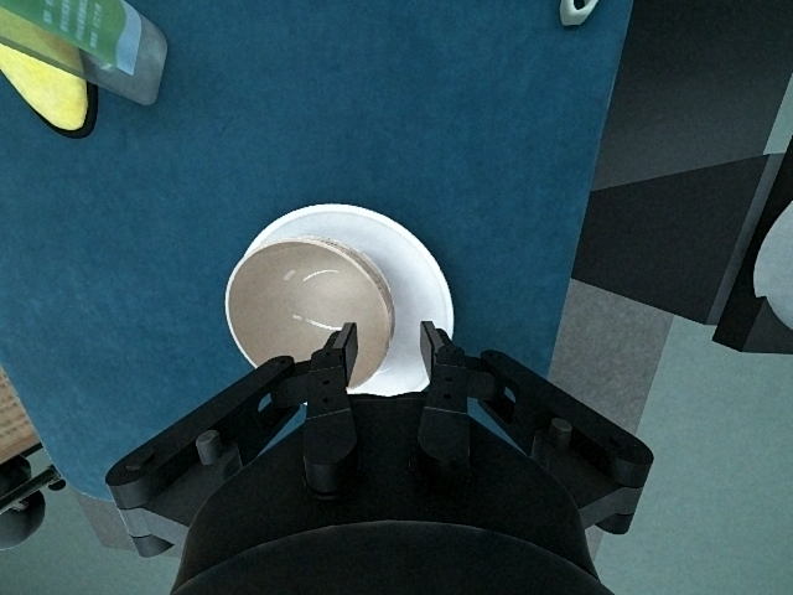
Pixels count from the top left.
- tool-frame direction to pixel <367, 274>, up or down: Up
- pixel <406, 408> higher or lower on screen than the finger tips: Lower
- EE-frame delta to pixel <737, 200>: 29.1 cm right, then 9.0 cm up, then 6.7 cm forward
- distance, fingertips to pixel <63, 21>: 28.3 cm
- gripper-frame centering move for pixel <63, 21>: 20.1 cm left, then 19.1 cm up
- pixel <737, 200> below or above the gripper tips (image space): Above
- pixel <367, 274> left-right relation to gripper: Left
